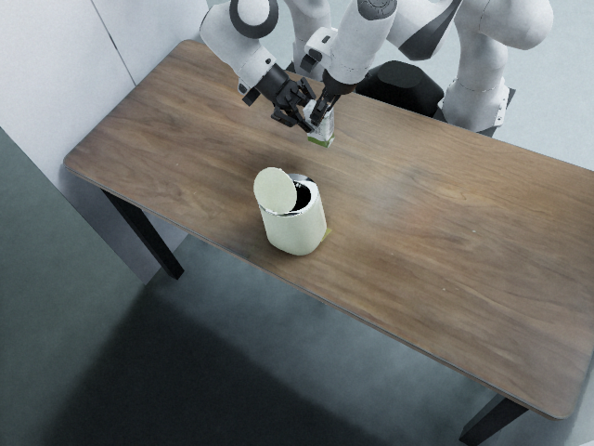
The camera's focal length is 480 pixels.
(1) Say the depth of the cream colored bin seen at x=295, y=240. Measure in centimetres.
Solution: roughly 106 cm
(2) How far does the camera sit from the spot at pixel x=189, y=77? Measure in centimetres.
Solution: roughly 149 cm
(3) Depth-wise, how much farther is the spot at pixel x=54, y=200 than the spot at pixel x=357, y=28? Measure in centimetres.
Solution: roughly 146 cm
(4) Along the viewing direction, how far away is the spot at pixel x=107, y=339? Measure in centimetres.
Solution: roughly 188 cm
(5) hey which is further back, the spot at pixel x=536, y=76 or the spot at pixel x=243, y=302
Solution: the spot at pixel x=536, y=76
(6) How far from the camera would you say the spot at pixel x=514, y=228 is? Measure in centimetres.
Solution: roughly 109 cm
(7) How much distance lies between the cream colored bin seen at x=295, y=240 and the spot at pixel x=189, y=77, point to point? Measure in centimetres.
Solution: roughly 73 cm
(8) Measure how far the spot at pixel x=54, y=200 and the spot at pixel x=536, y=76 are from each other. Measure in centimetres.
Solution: roughly 238 cm
